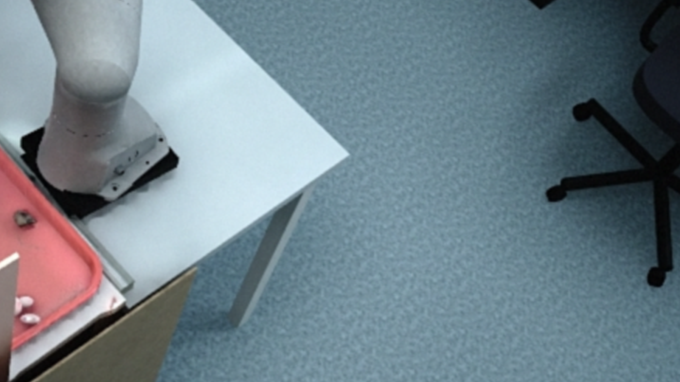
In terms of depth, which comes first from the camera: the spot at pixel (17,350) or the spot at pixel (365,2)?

the spot at pixel (17,350)

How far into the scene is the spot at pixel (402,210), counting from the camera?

around 2.80 m

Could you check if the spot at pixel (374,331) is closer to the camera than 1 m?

nope

